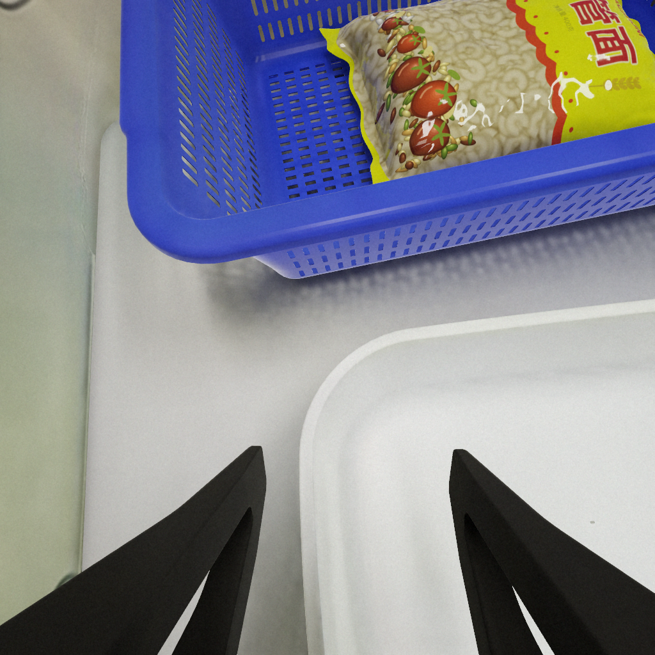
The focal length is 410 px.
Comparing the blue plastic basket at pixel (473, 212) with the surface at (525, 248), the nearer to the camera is the blue plastic basket at pixel (473, 212).
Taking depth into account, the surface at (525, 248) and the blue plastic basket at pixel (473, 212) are 7.5 cm apart.
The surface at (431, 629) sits 17.9 cm from the camera.
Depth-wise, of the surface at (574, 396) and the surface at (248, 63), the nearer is the surface at (574, 396).
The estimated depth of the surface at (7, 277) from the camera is 20.1 cm.
